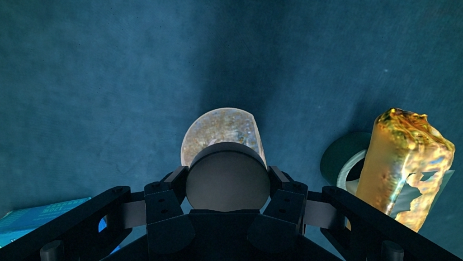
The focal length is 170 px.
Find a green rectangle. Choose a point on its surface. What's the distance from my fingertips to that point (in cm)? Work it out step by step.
Where the fingertips would meet: at (227, 177), depth ≈ 14.2 cm
Green rectangle: at (402, 199), depth ≈ 17.6 cm
Ahead = object depth - fingertip depth = 17.6 - 14.2 = 3.4 cm
Right of the fingertips ≈ 18.3 cm
Down from the fingertips ≈ 3.2 cm
Total distance = √(ahead² + right² + down²) = √(3.4² + 18.3² + 3.2²) = 18.9 cm
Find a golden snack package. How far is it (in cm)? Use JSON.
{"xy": [411, 146], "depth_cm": 16.0}
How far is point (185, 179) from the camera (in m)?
0.125
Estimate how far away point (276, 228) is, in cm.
4.9
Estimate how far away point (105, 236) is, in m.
0.083
